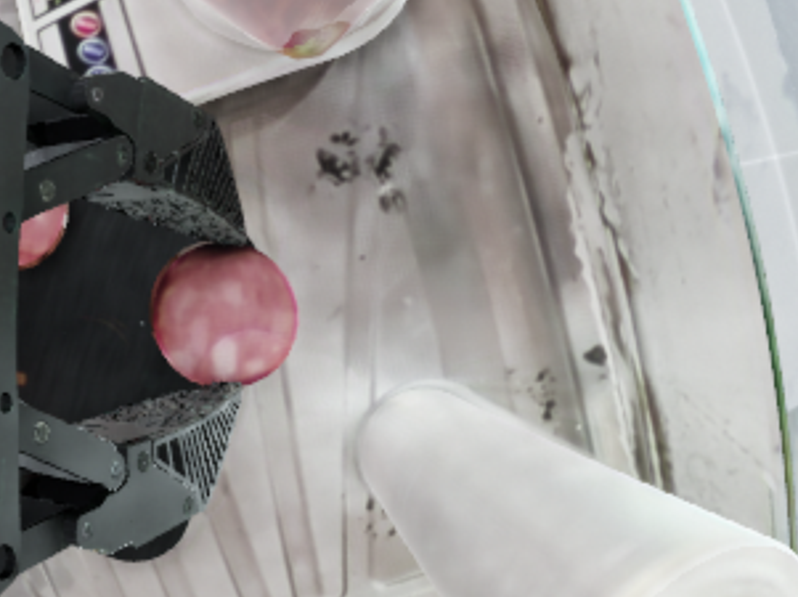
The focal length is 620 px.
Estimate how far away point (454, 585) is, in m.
0.149
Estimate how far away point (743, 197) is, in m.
0.147
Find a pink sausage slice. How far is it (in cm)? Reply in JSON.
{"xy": [239, 327], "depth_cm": 19.6}
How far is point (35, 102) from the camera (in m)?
0.095
